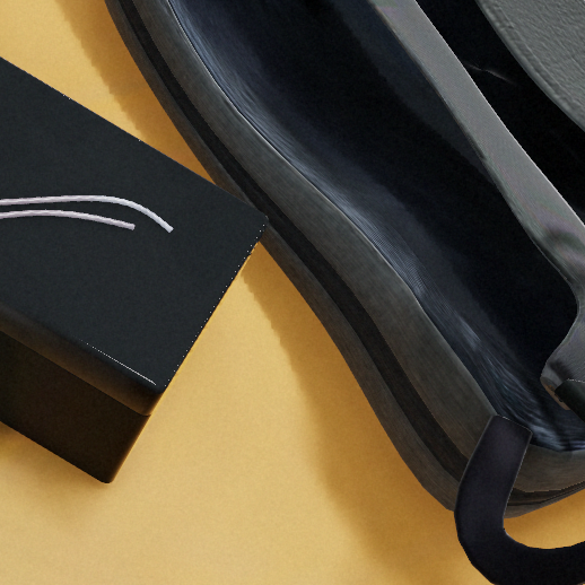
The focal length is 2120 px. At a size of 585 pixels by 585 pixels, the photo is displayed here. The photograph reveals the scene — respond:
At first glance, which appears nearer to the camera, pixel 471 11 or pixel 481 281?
pixel 481 281

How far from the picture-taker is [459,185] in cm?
114.9

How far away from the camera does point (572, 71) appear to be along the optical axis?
1179mm

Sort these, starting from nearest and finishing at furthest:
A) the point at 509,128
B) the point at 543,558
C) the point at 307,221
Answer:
the point at 543,558, the point at 307,221, the point at 509,128

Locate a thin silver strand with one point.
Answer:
(57, 200)

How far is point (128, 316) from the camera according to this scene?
3.263 ft

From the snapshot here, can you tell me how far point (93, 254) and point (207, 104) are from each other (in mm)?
178

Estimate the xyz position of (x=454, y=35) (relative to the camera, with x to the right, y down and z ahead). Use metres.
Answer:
(0.095, -0.151, 1.250)

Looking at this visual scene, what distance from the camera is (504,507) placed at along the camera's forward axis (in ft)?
3.230

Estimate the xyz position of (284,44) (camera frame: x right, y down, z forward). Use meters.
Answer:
(-0.005, -0.140, 1.194)

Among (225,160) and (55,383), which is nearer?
(55,383)

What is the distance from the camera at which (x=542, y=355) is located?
1061mm

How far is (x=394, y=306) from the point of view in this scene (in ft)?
3.508

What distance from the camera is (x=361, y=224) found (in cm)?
110.6

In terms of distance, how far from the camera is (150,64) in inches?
46.61

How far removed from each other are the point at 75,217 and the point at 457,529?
0.772 feet

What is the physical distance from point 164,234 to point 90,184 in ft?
0.143
